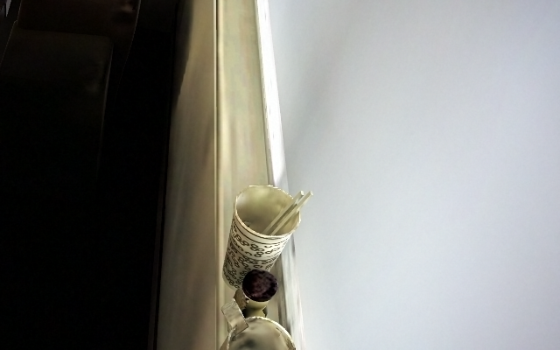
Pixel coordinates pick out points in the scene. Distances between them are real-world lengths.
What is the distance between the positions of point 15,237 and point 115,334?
43.0 cm

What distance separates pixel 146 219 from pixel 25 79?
0.66 meters

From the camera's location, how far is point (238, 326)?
730 mm

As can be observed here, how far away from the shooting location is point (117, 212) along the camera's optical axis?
1976 mm

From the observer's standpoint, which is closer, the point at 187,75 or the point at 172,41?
the point at 187,75

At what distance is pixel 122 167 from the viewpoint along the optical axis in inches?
82.74

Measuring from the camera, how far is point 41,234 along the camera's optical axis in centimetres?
184.6

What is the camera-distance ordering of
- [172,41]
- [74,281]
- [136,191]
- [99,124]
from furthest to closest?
1. [172,41]
2. [136,191]
3. [74,281]
4. [99,124]

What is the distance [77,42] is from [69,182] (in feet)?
1.43

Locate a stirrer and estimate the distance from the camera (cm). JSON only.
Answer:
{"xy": [309, 195], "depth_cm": 78.5}

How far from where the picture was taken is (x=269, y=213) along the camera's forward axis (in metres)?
0.85

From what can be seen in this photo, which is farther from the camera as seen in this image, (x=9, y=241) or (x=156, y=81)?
(x=156, y=81)

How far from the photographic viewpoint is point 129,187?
2055 millimetres

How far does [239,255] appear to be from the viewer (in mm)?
811

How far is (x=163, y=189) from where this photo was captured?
6.243 feet

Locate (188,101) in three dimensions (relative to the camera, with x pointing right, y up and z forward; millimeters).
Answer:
(-236, 189, 1586)

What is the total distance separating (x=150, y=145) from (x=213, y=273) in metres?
1.38

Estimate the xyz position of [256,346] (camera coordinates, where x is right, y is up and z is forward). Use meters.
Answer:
(-0.030, -0.223, 0.801)
